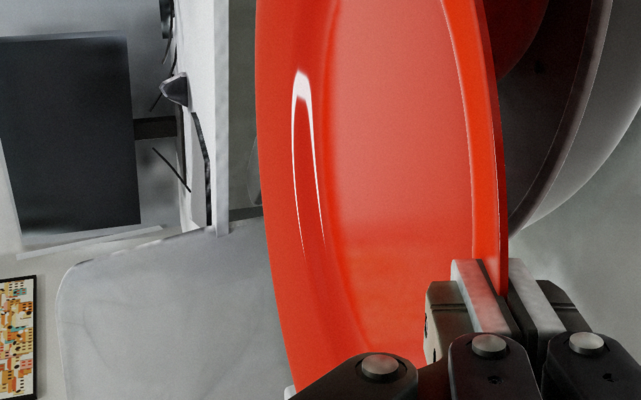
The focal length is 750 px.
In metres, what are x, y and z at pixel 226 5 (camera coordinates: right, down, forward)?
(-0.161, -0.332, 1.272)

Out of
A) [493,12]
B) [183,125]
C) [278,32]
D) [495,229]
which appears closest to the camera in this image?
[495,229]

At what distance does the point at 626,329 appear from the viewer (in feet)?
1.027

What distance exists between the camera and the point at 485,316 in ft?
0.445

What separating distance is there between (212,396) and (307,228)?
1.260 m

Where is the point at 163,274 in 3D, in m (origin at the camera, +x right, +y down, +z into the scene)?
(-0.338, 0.161, 1.604)

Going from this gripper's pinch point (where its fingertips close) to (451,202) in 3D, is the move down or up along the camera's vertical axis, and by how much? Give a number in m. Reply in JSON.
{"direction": "up", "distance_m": 0.022}

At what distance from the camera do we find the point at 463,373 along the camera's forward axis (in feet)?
0.375

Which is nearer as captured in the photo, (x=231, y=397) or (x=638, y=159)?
(x=638, y=159)

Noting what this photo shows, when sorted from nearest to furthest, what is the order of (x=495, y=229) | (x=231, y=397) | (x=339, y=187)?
(x=495, y=229) < (x=339, y=187) < (x=231, y=397)

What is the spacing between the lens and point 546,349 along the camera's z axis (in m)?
0.130

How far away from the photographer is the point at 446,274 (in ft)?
0.715

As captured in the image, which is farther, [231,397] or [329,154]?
[231,397]

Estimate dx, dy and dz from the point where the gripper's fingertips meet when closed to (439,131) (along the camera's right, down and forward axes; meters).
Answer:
(-0.002, -0.042, 0.047)

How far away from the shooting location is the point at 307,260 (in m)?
0.351

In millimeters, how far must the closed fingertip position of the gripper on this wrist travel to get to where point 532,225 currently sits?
221

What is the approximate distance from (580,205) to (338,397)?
253 millimetres

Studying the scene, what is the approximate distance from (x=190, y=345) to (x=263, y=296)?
18.6 centimetres

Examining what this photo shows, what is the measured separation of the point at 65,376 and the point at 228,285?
379 mm

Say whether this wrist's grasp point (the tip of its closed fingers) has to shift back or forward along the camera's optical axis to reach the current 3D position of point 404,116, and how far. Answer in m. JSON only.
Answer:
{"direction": "forward", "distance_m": 0.072}

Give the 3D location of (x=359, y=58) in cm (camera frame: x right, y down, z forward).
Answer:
(1.5, -5.3, 27.7)

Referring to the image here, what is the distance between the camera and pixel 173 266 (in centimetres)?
160.8

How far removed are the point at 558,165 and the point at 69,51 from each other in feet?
6.016

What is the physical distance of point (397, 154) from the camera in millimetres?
248

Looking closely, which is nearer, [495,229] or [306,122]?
[495,229]

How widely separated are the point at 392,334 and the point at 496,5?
0.432ft

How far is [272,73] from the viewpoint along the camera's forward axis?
0.359 meters
